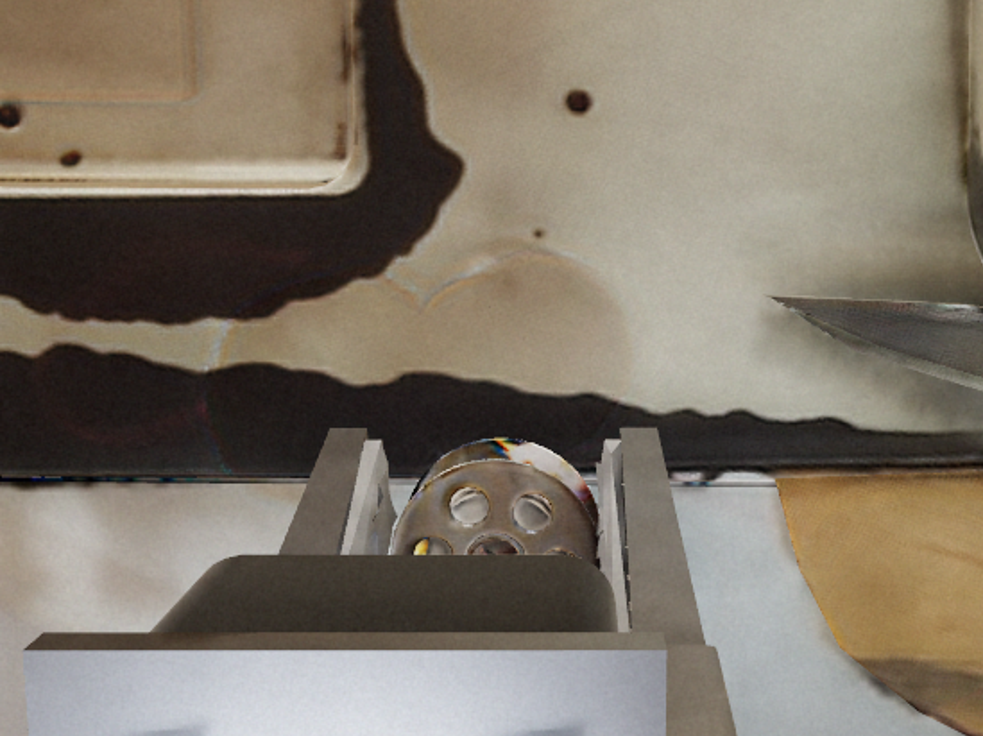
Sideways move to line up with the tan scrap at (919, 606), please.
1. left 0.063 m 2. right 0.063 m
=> 2.
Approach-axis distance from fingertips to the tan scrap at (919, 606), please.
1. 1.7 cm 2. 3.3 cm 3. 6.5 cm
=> 1.
